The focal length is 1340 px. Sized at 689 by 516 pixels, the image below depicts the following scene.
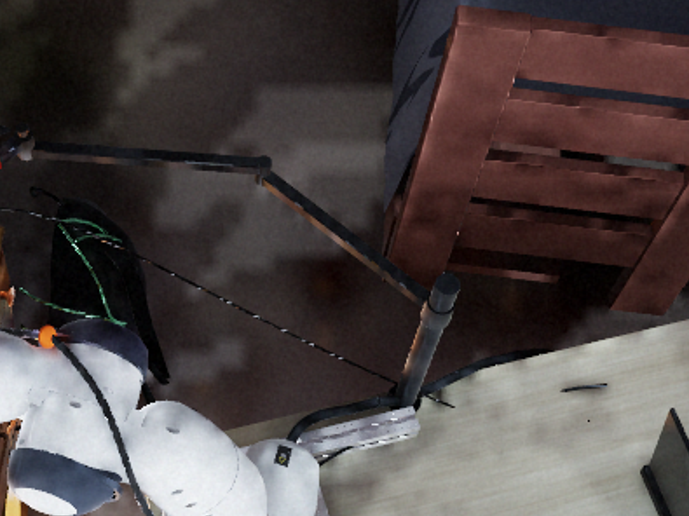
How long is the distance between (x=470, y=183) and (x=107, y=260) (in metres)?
0.734

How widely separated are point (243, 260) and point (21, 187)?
1.794 feet

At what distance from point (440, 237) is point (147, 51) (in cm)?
94.7

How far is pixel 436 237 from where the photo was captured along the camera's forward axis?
288.3cm

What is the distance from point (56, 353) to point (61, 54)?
2009 millimetres

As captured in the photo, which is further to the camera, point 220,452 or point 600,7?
point 600,7

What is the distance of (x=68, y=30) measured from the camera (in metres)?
3.330

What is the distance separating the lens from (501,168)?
265.0 centimetres

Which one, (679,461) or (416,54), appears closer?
(679,461)

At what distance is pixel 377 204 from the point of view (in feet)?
10.427

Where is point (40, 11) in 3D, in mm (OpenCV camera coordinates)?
(-761, -619, 3350)

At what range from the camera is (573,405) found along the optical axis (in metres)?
2.191

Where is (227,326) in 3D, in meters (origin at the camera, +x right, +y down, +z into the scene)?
(-0.260, 0.153, 2.980)

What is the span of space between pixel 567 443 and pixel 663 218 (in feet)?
2.519

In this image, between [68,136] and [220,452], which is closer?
[220,452]

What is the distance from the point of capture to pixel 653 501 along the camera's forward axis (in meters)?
2.109

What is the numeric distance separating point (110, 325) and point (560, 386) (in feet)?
3.224

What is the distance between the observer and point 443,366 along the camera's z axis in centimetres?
299.0

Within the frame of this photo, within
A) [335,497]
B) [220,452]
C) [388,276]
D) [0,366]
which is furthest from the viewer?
[335,497]

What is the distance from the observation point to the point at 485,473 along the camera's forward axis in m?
2.117

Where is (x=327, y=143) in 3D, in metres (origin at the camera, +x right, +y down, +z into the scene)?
(-0.042, -0.275, 3.247)

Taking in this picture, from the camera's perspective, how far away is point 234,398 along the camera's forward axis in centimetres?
289.8

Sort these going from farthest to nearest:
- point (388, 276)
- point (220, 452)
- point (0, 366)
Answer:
1. point (388, 276)
2. point (220, 452)
3. point (0, 366)
